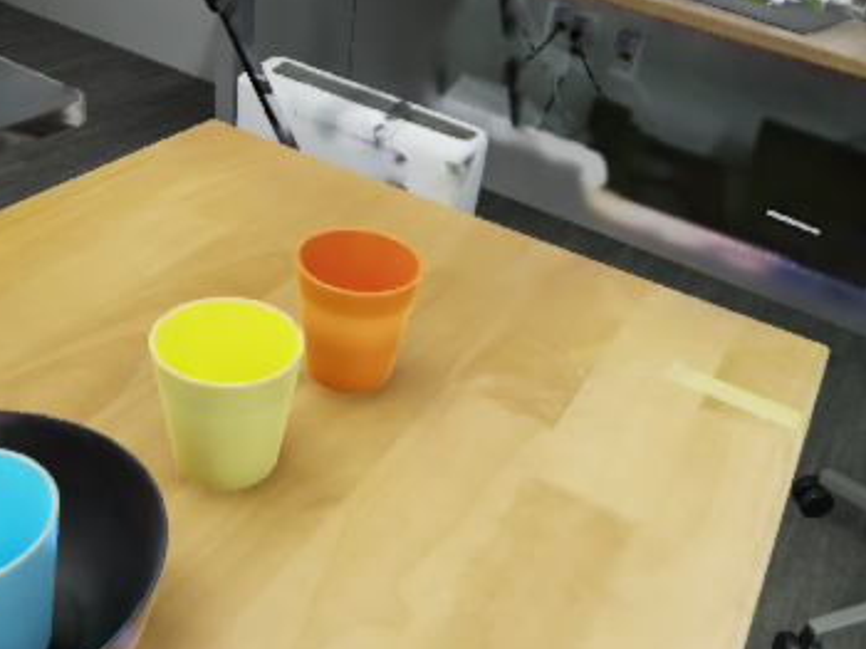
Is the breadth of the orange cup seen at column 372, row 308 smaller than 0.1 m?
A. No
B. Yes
B. Yes
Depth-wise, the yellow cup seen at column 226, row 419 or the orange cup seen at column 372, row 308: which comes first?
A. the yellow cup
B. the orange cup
A. the yellow cup
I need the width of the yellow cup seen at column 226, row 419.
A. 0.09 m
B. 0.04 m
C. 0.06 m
C. 0.06 m
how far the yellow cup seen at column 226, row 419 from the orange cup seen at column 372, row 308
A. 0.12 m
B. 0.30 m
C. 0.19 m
A. 0.12 m
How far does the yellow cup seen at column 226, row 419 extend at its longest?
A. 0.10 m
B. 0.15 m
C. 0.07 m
A. 0.10 m
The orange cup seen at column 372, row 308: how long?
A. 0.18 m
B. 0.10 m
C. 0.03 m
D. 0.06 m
B. 0.10 m
